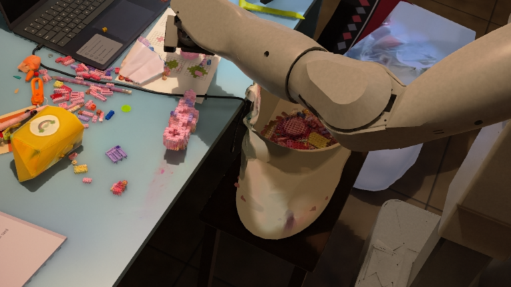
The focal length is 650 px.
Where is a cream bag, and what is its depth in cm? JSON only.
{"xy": [261, 182], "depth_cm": 132.1}
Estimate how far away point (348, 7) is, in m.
2.204
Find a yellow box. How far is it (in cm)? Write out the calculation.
Location: (30, 153)
Edge pixels: (15, 162), (76, 116)
Span in pixels = √((76 − 15)² + (162 − 116)²) = 76 px
True span ≈ 13.1 cm
Distance = focal length × true span ÷ span in pixels = 650 × 13.1 ÷ 76 = 112.0 cm
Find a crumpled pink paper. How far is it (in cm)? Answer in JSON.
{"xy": [137, 66], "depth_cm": 136.3}
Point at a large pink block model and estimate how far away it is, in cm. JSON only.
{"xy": [177, 133], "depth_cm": 119.4}
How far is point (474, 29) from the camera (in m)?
2.921
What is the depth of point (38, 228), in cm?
108.0
